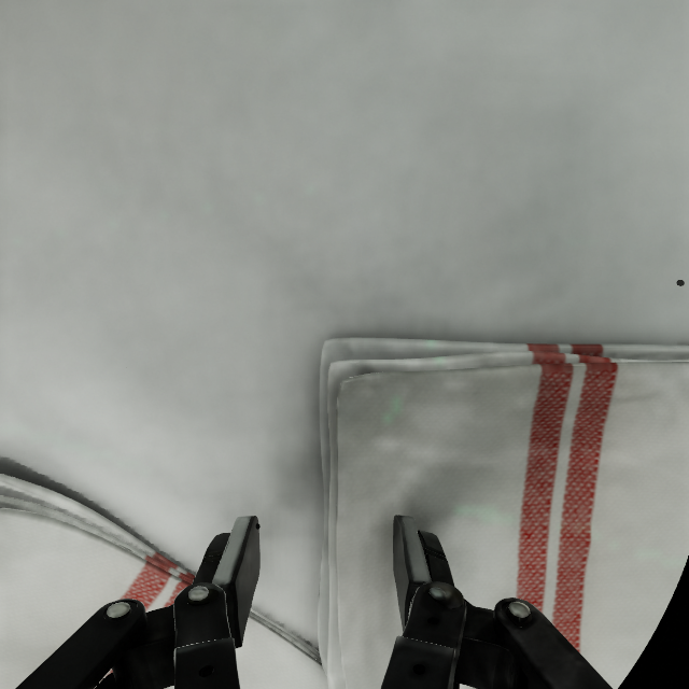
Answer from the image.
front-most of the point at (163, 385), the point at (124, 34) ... The point at (124, 34).
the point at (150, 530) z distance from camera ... 0.200 meters.
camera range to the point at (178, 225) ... 0.174 meters.
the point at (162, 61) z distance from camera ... 0.163 meters.
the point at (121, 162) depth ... 0.170 meters.
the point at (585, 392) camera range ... 0.175 meters.
